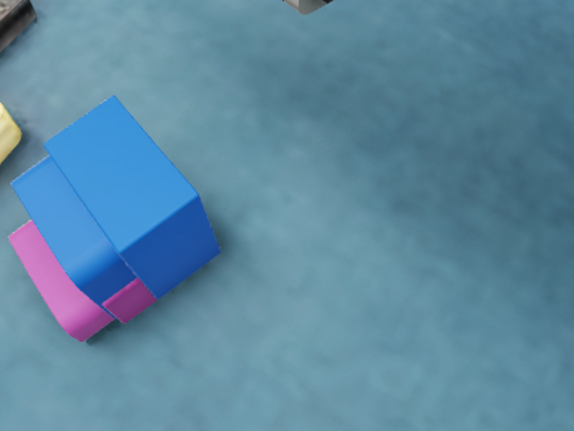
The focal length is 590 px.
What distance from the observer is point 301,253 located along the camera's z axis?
27.2cm

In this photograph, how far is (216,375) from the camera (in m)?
0.250

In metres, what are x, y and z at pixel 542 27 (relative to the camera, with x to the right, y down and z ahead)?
(0.157, -0.108, 0.323)

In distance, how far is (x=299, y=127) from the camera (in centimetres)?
30.0

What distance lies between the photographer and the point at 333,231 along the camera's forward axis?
276 millimetres

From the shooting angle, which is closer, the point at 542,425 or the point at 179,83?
the point at 542,425

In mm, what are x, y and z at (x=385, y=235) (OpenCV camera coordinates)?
(46, 10, 274)

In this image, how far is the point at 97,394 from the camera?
0.808 feet

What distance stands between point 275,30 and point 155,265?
6.49 inches

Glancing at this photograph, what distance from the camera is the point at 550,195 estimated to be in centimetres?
27.9

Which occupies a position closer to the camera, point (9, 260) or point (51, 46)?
point (9, 260)

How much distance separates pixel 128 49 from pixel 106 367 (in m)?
0.183

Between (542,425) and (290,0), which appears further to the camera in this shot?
(542,425)

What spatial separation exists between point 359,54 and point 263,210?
0.107 metres

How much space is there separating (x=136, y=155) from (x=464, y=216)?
0.510 feet

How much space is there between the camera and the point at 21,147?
0.987 feet

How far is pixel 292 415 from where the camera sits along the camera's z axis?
242mm
